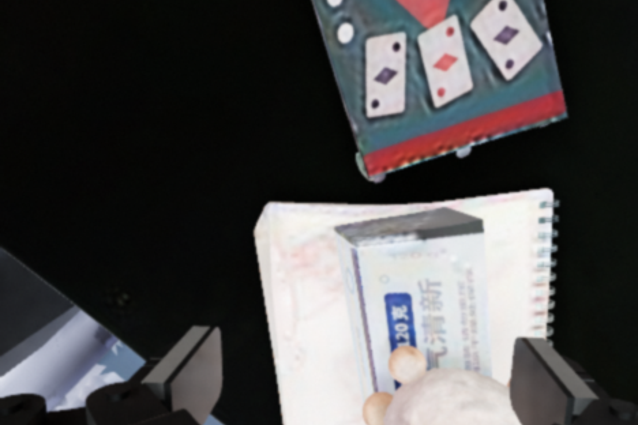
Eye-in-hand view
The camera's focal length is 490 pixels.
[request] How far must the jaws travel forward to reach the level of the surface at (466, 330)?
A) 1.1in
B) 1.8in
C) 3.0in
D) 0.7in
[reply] C
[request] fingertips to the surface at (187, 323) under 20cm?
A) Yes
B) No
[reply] A
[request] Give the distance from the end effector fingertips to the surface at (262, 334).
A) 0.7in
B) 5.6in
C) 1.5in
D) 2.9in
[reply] B
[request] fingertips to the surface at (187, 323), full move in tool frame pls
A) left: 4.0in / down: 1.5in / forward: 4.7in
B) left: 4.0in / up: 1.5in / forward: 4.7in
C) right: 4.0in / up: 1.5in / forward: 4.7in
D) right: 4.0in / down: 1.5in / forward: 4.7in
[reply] A
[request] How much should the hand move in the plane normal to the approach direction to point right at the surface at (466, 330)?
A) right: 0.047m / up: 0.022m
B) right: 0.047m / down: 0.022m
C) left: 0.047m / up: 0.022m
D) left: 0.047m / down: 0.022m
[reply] B
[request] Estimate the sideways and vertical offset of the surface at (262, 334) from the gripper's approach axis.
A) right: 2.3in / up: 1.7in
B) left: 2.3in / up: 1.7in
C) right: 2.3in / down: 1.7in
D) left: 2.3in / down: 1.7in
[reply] D
